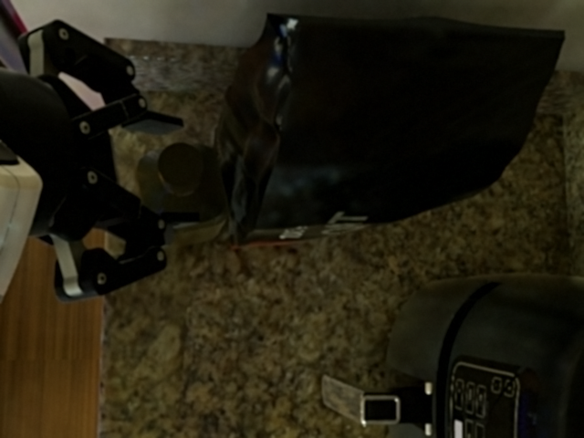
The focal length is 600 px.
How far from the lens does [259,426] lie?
2.338 ft

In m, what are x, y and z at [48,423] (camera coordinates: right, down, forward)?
(-0.602, 0.507, 1.483)

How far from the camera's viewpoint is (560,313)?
1.599 feet

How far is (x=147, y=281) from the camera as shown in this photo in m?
0.708

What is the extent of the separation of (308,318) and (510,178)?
33.2cm

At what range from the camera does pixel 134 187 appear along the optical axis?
2.355 feet

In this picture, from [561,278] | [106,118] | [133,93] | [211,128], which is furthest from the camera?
[211,128]

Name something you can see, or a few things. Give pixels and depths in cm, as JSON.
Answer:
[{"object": "bottle", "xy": [183, 173], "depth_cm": 42.4}]

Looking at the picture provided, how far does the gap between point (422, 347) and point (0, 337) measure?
1231 mm

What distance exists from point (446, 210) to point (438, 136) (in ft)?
0.874

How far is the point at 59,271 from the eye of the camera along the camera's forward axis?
0.296 m

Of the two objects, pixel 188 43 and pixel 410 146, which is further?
pixel 188 43

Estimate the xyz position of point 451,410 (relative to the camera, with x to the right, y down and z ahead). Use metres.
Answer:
(0.150, 0.180, 0.562)

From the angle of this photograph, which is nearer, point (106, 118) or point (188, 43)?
point (106, 118)

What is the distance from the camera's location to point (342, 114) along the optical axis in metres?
0.507

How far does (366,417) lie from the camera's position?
0.581 metres

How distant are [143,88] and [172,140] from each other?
71 mm

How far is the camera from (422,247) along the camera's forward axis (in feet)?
2.534
